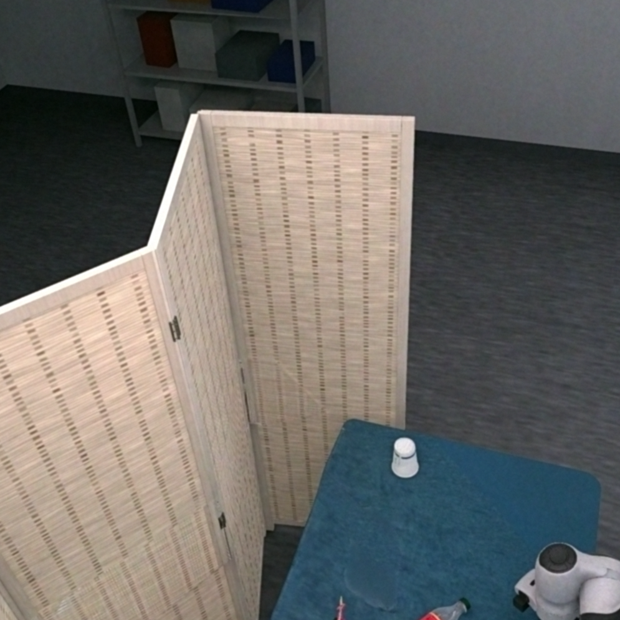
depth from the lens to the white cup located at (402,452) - 210 cm.
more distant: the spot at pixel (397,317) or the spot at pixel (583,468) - The spot at pixel (583,468).
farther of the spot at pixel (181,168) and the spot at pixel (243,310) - The spot at pixel (243,310).
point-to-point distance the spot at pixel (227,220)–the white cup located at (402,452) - 79 cm.
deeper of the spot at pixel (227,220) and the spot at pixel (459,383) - The spot at pixel (459,383).
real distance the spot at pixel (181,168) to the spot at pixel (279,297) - 60 cm.
